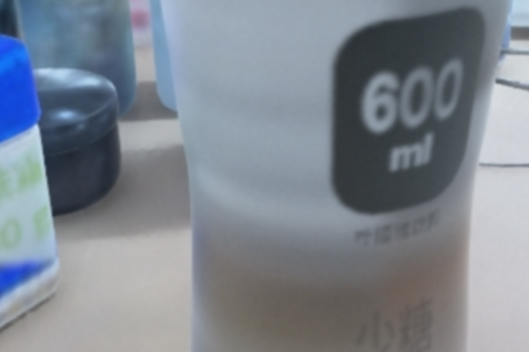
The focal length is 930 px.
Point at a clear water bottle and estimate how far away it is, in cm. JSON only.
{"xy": [299, 67], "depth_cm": 16.6}
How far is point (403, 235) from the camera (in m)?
0.19
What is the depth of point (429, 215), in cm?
18.8
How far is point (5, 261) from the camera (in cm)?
29.8
